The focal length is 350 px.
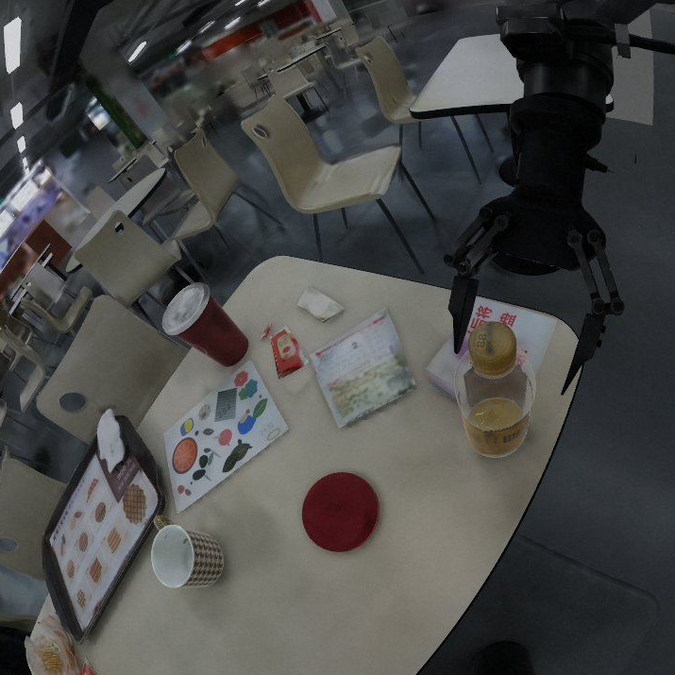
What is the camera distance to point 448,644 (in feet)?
1.727

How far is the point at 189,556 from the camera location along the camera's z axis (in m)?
0.370

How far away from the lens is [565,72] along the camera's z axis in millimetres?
143

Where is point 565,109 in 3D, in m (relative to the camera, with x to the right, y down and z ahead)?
(0.140, -0.142, 0.151)

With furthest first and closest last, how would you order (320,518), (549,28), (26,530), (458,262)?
(26,530), (320,518), (458,262), (549,28)

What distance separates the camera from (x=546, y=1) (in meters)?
0.127

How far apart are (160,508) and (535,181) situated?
57.5 cm

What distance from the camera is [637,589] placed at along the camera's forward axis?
0.406m

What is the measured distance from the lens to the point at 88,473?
0.553 meters

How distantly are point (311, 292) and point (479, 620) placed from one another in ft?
2.499

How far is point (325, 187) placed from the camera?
4.740 feet

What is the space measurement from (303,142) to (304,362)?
1329 millimetres

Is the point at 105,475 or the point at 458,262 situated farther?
the point at 105,475

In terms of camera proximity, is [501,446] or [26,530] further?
[26,530]

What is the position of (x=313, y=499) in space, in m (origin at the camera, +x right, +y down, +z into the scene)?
(-0.027, 0.180, 0.359)

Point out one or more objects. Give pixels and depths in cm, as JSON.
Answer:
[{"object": "clear plastic bottle", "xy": [497, 406], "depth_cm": 20.5}, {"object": "red round coaster", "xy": [350, 524], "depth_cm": 32.7}, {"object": "chair", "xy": [366, 180], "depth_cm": 129.9}, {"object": "flat rectangular packet", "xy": [364, 364], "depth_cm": 43.1}, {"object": "dark serving tray", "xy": [151, 470], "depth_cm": 46.1}, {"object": "red paper cup", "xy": [224, 348], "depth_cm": 50.3}]

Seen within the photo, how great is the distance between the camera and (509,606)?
526 millimetres

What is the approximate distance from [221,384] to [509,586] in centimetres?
71.6
